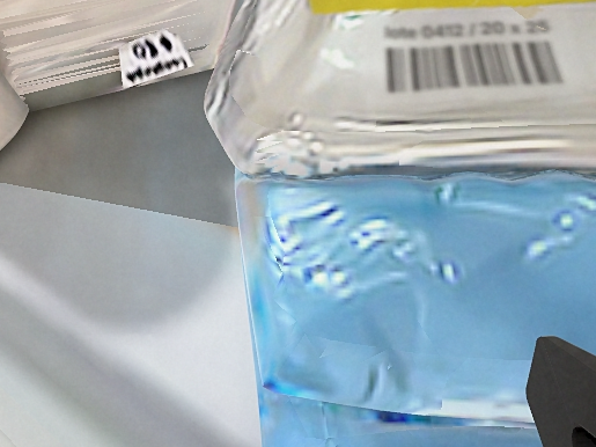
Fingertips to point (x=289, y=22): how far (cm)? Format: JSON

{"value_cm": 12}

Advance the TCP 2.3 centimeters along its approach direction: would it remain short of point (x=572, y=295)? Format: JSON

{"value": true}

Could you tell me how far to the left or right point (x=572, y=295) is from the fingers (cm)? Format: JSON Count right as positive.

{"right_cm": 8}

